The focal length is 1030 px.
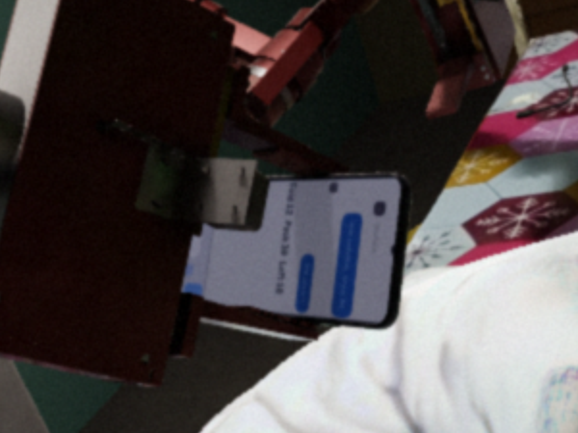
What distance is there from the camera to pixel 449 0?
0.77m

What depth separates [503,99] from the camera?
125.6 centimetres

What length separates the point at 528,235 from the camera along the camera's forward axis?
0.90 m

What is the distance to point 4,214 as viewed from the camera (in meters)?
0.38

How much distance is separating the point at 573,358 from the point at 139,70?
23.9cm

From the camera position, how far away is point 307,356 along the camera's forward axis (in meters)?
0.67

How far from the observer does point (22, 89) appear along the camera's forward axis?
0.40m

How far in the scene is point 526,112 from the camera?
1168mm

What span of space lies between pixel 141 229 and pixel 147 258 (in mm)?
12

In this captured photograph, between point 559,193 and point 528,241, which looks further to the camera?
point 559,193

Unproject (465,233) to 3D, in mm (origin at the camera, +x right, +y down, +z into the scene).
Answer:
(160, 16, 943)

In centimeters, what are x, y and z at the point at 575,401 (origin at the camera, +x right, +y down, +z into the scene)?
(13.0, 8.4, 47.3)

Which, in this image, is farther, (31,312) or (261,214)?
(261,214)

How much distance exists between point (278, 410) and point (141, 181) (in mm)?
247

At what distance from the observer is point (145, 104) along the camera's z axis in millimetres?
419

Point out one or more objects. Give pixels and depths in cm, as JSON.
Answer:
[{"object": "bunched white cloth", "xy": [469, 387], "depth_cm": 50.2}]

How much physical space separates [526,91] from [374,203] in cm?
83.2

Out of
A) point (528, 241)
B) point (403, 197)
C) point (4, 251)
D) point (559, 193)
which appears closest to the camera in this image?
point (4, 251)
